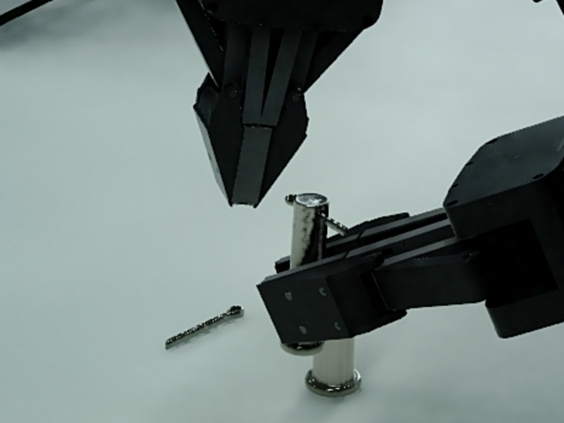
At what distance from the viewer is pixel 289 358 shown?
1046mm

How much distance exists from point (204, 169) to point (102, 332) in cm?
20.7

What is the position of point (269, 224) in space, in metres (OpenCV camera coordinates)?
(-0.007, 0.007, 1.186)

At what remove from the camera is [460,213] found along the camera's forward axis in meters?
0.784

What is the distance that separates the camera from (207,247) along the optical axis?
1159mm

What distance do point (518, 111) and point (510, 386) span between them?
349mm

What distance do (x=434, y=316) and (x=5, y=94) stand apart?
38.9 centimetres

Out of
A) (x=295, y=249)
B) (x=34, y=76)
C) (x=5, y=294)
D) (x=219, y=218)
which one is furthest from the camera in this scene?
(x=34, y=76)

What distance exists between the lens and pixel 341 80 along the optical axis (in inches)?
54.54

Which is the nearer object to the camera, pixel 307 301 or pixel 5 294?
pixel 307 301

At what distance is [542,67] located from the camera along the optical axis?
140.8cm

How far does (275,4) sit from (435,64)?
0.519 meters

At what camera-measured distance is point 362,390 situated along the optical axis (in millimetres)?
1017

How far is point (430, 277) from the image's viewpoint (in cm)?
79.7

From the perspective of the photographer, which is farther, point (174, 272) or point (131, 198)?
point (131, 198)

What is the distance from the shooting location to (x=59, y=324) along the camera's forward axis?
1078 mm

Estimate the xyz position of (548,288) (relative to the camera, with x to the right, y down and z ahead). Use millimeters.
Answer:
(97, 28, 789)
